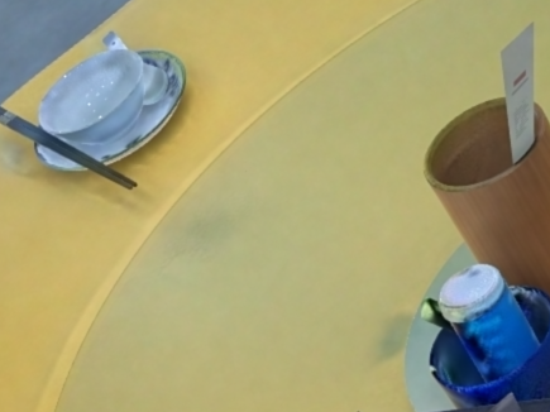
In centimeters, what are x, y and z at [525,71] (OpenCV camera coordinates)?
(17.7, -9.5, 218.9)

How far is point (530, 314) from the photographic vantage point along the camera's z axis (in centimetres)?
233.5

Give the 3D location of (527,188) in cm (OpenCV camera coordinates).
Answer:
(18.5, -1.3, 227.2)

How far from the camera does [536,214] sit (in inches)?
89.96

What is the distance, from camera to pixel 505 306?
2.27m

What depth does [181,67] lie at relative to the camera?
2.92m

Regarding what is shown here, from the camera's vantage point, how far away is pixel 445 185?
2.28m

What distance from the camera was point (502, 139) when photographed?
235.5 cm

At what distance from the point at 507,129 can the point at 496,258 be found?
103 mm

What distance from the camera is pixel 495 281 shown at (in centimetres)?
225.8

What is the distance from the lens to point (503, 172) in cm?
226.1
